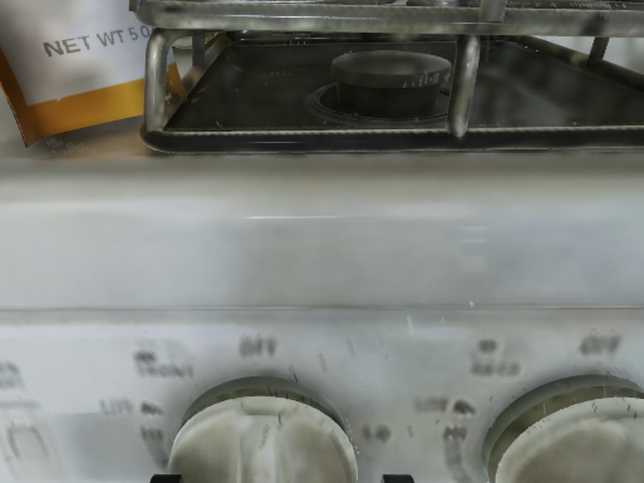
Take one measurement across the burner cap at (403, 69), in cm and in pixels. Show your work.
Real size ≈ 5.8 cm
Edges: (331, 69), (450, 69)
Size in pixels = 450 − 331 = 119 px
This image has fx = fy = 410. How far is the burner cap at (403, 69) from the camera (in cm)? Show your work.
Distance = focal length × real size / size in pixels = 410 × 5.8 / 119 = 20.0 cm
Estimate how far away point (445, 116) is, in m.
0.200
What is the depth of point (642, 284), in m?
0.096
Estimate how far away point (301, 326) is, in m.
0.104
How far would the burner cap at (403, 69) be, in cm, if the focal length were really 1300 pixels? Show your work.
Distance = focal length × real size / size in pixels = 1300 × 5.8 / 119 = 63.4 cm
